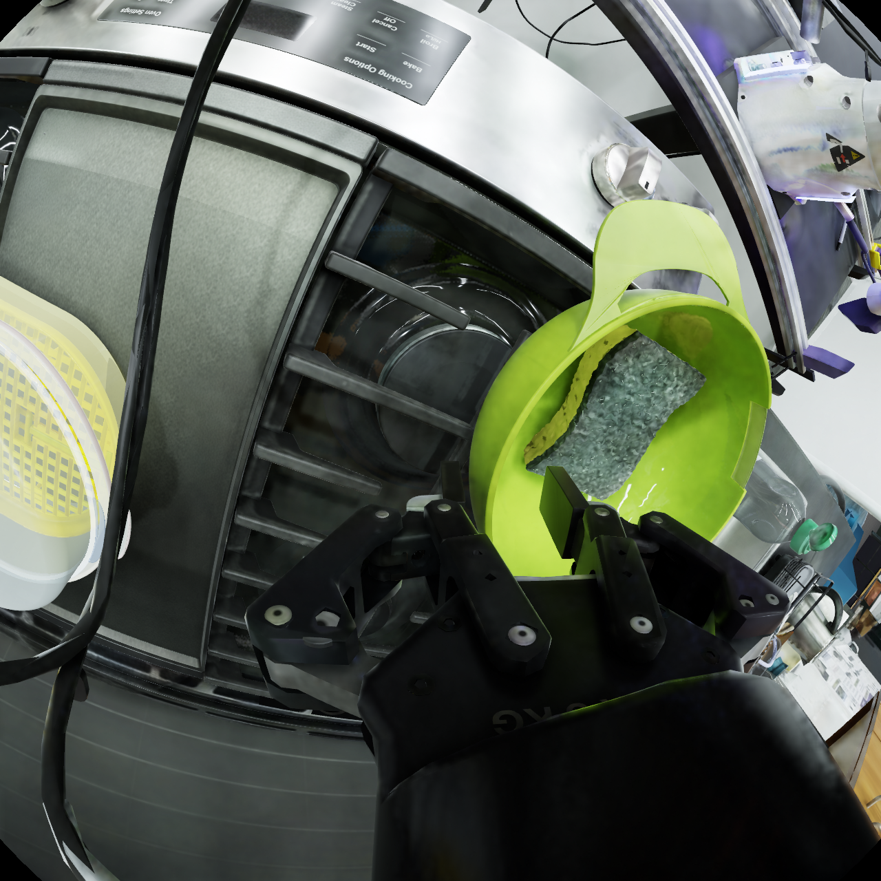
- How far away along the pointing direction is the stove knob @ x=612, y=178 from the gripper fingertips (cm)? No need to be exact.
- 10 centimeters
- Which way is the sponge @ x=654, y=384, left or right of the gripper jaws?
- Right
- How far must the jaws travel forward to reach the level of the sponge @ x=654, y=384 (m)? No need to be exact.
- 0.05 meters
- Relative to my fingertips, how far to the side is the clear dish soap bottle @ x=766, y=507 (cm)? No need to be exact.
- 24 centimeters to the right
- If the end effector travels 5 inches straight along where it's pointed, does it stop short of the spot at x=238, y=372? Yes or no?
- No
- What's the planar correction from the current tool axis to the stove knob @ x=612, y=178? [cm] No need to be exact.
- 9 centimeters to the right, 16 centimeters up
